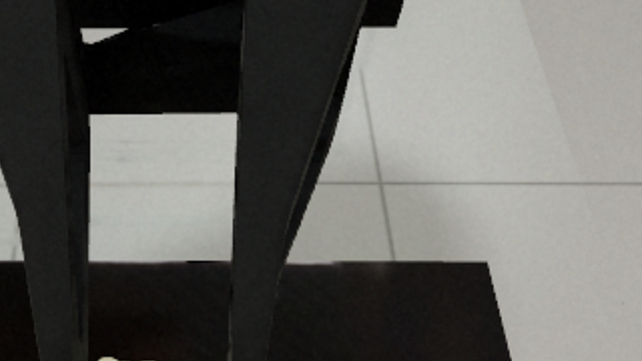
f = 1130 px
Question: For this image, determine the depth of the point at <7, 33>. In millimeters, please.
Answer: I'd estimate 169 mm.

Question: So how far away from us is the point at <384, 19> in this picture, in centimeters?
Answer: 24.7 cm, roughly.

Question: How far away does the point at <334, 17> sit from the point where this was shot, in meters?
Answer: Its depth is about 0.178 m.

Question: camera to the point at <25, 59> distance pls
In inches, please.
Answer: It's 6.7 in away.

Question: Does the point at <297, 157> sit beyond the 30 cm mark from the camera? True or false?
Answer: False.

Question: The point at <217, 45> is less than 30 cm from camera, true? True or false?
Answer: True.

